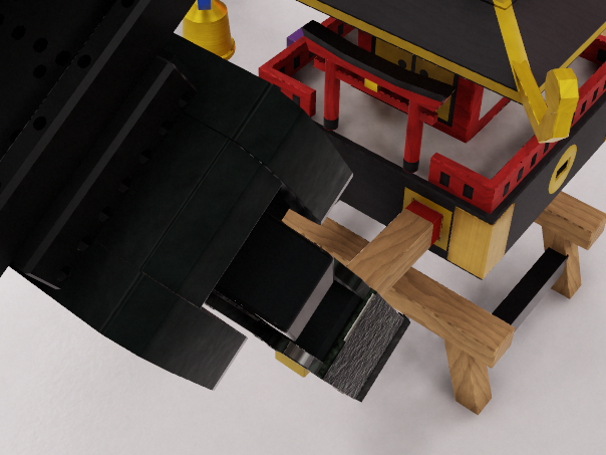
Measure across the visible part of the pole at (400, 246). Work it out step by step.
Actual size ≈ 1.8 cm
Edge pixels: (383, 229), (416, 262)
Size in pixels = √((416 − 383)² + (262 − 229)²) = 47 px
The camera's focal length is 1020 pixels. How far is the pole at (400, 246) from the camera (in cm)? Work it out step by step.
Depth = focal length × actual size ÷ size in pixels = 1020 × 1.8 ÷ 47 = 39.1 cm
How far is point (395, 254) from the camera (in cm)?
36.3
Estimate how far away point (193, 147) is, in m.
0.188
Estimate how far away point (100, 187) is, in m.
0.175
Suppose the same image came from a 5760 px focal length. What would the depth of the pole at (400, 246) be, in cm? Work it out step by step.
Depth = focal length × actual size ÷ size in pixels = 5760 × 1.8 ÷ 47 = 220.6 cm
